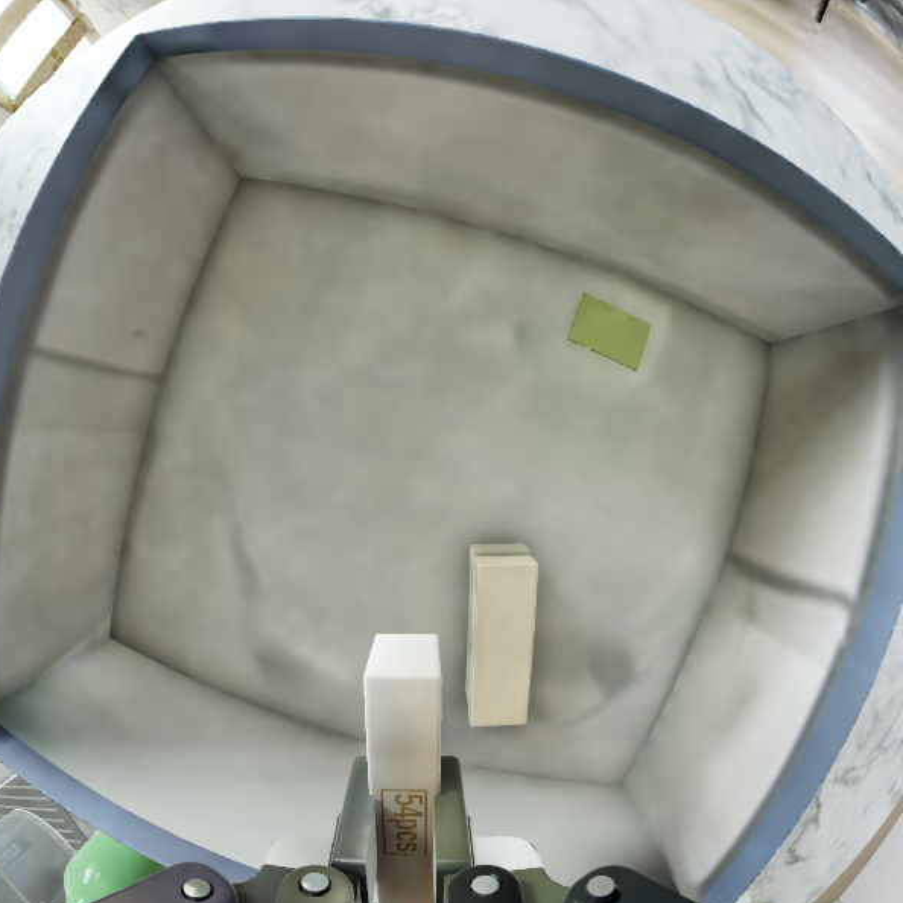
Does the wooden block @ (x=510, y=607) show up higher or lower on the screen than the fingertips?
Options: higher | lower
higher
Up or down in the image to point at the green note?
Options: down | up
up
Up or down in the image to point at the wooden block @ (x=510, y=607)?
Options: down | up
up
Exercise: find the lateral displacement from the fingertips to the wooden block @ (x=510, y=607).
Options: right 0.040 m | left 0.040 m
right 0.040 m
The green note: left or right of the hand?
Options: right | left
right
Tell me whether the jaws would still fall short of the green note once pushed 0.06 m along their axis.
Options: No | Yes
Yes
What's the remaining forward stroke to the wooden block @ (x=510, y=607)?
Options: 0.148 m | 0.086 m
0.086 m
